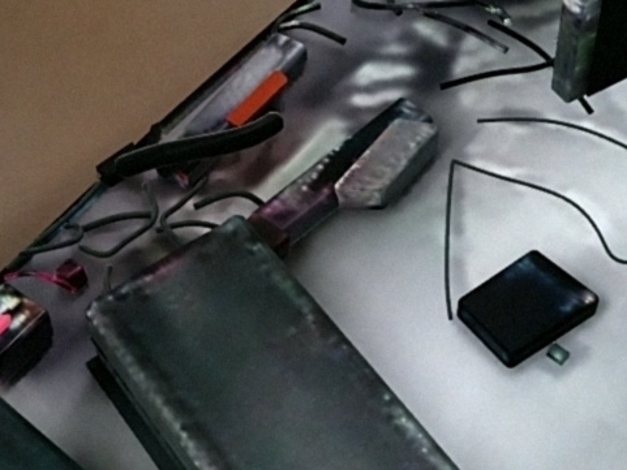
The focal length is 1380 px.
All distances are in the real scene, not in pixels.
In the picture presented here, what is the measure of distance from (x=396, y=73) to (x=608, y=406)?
0.30 meters

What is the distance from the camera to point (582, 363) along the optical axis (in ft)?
2.77

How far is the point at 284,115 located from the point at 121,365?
0.26m

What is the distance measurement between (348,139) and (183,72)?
14.3 centimetres

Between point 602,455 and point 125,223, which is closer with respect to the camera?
point 602,455

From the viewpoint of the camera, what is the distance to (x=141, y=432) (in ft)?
2.70

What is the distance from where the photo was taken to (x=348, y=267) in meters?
0.89

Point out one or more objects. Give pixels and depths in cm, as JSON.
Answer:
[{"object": "small black box", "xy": [559, 302], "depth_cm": 85.1}]

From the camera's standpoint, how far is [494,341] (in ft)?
2.75

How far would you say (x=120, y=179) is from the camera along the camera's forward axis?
0.94m

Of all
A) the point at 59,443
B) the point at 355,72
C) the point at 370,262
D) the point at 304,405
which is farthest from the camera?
the point at 355,72

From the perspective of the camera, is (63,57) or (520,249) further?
(63,57)

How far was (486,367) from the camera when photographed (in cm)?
84.4

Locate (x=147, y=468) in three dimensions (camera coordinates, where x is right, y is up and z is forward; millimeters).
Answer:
(-98, -138, 811)

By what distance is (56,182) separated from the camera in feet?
3.07

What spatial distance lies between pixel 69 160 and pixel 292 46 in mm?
181

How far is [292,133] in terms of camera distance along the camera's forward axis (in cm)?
96.5

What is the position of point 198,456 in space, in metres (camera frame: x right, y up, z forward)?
(-0.063, -0.121, 0.751)
